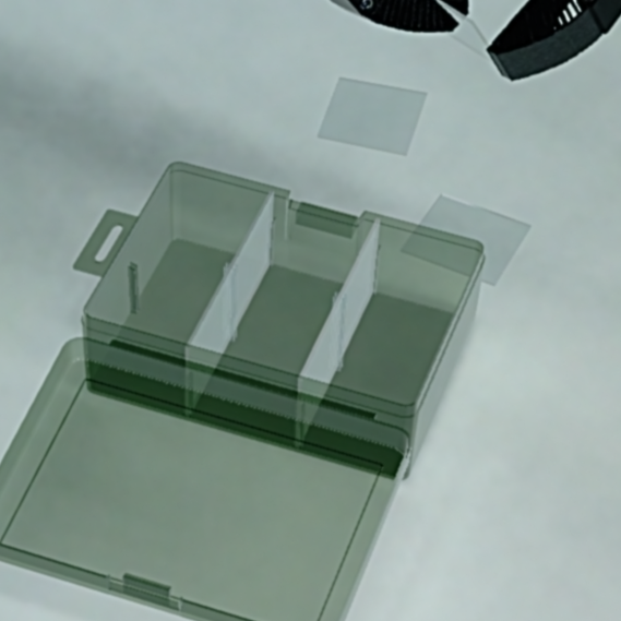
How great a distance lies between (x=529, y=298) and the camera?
3.950 ft

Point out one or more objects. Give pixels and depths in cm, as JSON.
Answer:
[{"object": "short clear divider", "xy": [346, 118], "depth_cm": 128.9}, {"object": "long clear divider", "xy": [228, 303], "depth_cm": 115.1}]

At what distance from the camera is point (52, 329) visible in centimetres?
117.6

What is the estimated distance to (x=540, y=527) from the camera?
3.615 feet

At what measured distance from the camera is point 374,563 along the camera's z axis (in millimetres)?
1084

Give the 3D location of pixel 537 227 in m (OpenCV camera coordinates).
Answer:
(0.113, -0.041, 1.240)

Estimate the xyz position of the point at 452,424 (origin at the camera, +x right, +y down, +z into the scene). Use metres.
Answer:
(0.065, 0.052, 1.144)

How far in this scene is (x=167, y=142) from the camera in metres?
1.27

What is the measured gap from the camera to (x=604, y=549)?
109.4 centimetres

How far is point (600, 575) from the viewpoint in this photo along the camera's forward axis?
108.4 centimetres

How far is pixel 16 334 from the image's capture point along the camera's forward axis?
1173 millimetres
